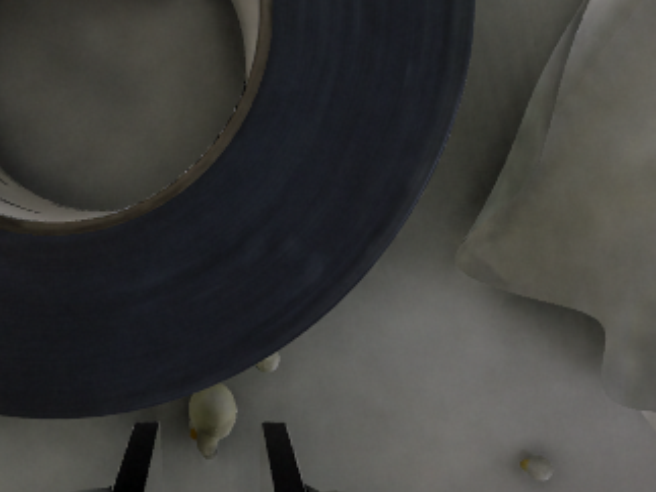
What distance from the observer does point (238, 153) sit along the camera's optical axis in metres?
0.103

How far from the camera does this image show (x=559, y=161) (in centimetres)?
17.6

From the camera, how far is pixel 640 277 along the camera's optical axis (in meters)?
0.141

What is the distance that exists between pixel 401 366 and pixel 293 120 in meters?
0.098

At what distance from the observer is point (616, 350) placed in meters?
0.135

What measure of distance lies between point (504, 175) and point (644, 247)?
34 mm

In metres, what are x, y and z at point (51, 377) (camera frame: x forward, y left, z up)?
(0.100, 0.052, -0.025)

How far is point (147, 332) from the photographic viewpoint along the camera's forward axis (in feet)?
0.337

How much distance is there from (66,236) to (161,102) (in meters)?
0.065

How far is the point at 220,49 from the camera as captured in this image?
15.3cm

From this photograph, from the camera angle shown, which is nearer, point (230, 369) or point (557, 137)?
point (230, 369)

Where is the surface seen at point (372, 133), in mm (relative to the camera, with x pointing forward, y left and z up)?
(107, -7, 21)

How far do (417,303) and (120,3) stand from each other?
0.392ft

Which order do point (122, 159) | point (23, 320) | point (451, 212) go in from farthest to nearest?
point (451, 212), point (122, 159), point (23, 320)

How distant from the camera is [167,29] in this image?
14.9 cm

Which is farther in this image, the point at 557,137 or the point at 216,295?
the point at 557,137

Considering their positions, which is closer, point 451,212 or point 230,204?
point 230,204

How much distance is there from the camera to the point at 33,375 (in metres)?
0.099

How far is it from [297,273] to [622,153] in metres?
0.106

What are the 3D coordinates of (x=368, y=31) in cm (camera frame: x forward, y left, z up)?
(10.5, -0.6, 3.9)

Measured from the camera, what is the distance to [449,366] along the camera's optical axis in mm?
181

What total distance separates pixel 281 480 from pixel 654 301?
8.5 centimetres

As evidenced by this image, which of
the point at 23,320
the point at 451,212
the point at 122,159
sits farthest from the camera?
the point at 451,212
